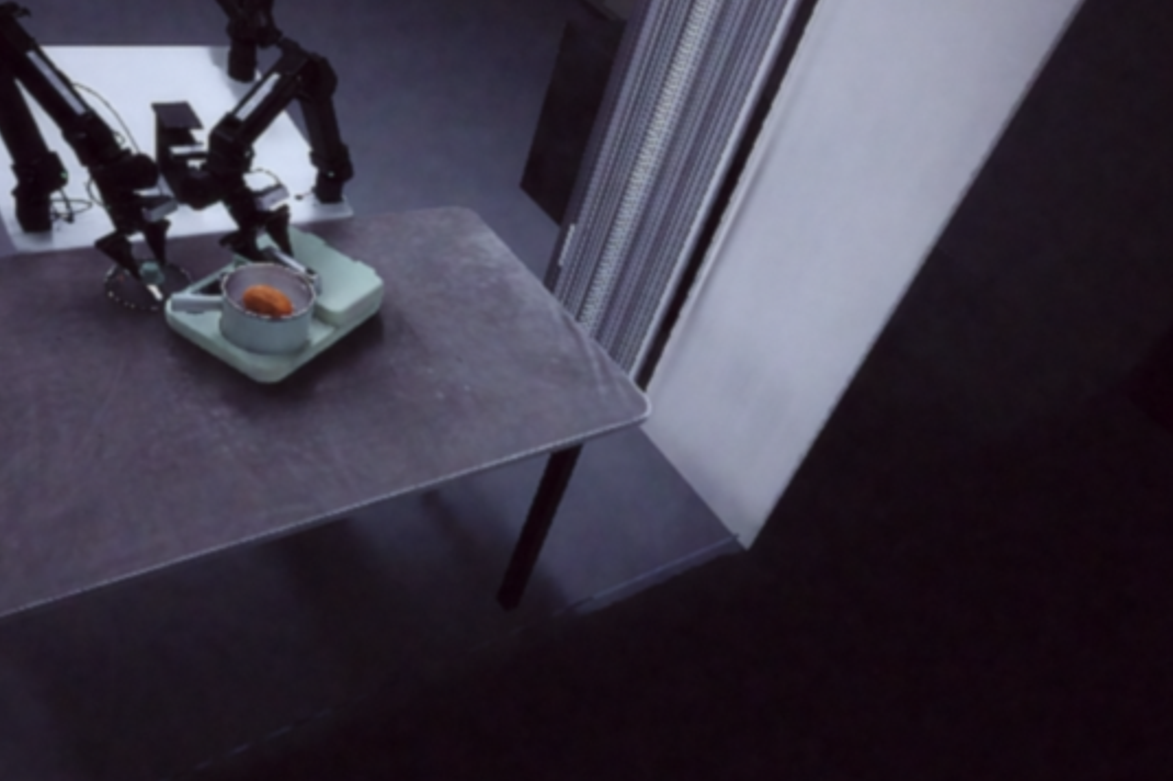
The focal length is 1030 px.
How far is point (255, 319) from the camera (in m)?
1.781
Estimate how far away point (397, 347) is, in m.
2.048
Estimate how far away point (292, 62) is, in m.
1.913
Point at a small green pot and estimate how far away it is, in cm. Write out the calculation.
Location: (240, 323)
Opposite edges: (171, 309), (312, 309)
Apparent span = 312 − 171 = 141 px
True span ≈ 23.7 cm
Distance = focal length × true span ÷ apparent span = 1030 × 23.7 ÷ 141 = 173.1 cm
